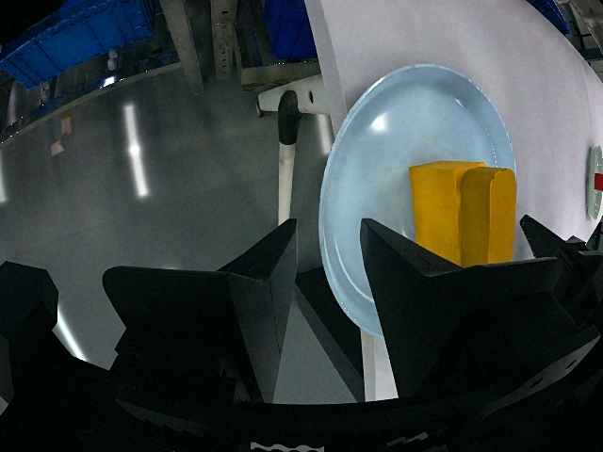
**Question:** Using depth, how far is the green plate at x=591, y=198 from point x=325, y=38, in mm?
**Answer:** About 635 mm

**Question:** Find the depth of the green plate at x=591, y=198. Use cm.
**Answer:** About 29.6 cm

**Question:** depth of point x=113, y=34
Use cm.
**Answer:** About 37.3 cm

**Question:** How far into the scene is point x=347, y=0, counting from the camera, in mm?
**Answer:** About 119 mm

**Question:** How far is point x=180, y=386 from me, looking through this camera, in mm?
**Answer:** About 38 mm

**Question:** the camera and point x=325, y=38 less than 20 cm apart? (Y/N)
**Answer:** Y

